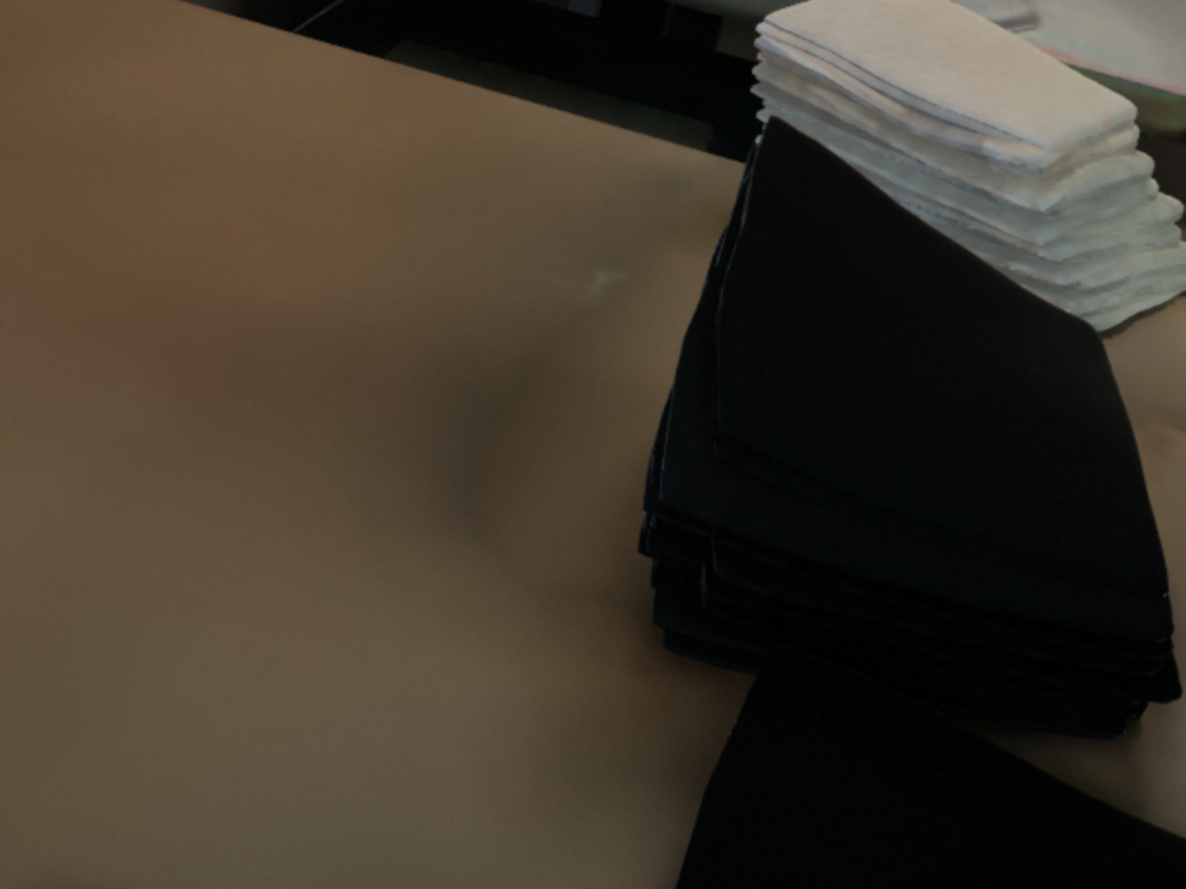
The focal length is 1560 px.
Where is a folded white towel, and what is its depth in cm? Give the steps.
Location: (911, 78)
Edge pixels: (809, 0), (1082, 148)
Size in pixels = √((1082 - 809)² + (148 - 0)²) = 311 px
Physical size ≈ 16.5 cm
Distance from the camera = focal length × physical size / size in pixels = 1560 × 16.5 / 311 = 82.8 cm
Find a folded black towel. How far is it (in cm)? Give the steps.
Location: (830, 391)
Edge pixels: (698, 303), (1142, 471)
Size in pixels = √((1142 - 698)² + (471 - 303)²) = 475 px
Physical size ≈ 16.5 cm
Distance from the camera = focal length × physical size / size in pixels = 1560 × 16.5 / 475 = 54.2 cm
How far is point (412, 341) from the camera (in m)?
0.66
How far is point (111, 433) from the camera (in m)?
0.56
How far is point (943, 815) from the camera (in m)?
0.45
